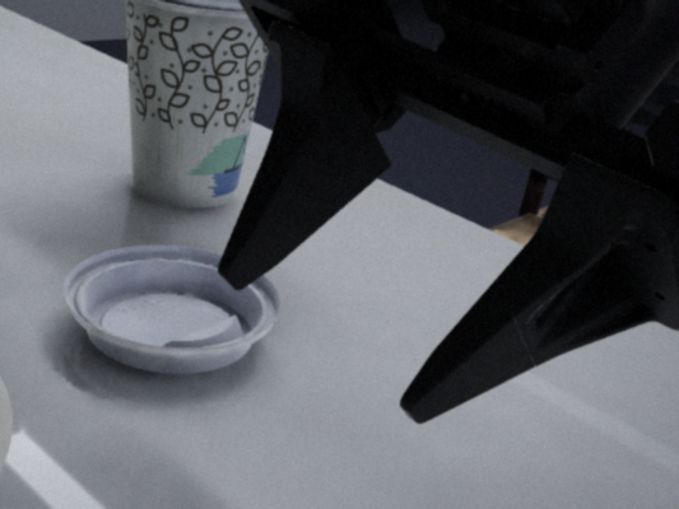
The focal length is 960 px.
Prompt: Need depth of the white plastic lid located at 144,289 from the camera. Write numbers in words.
Response: Forty-four centimetres

Prompt: Work out how far pixel 441,96 is from the patterned paper cup located at 191,135. Write numbers in words.
Response: Twenty-six centimetres

Prompt: the depth at the patterned paper cup located at 191,135? Write numbers in words.
Response: Fifty-two centimetres

Prompt: What's the camera depth reading for pixel 596,290? Write numbers in words.
Response: Twenty-five centimetres

Prompt: Does the camera see pixel 163,122 from a shorter distance than pixel 652,307?
Response: No

